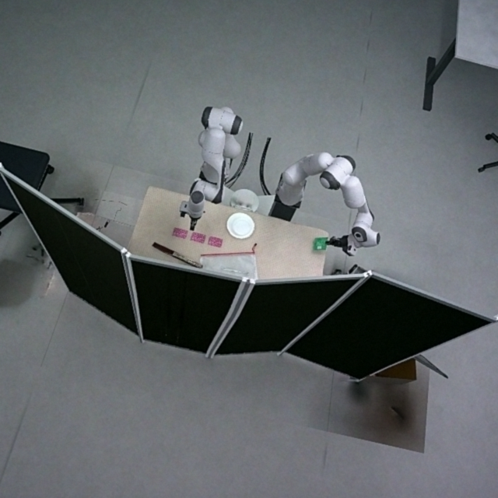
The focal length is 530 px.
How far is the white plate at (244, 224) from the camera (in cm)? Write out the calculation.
Real span ~ 17.0 cm
Edge pixels: (227, 225), (254, 225)
Apparent span = 254 - 227 = 27 px
Depth = focal length * real span / apparent span = 530 * 17.0 / 27 = 333.7 cm
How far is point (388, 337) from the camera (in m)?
2.840
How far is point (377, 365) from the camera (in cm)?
336.1
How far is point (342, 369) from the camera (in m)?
3.692
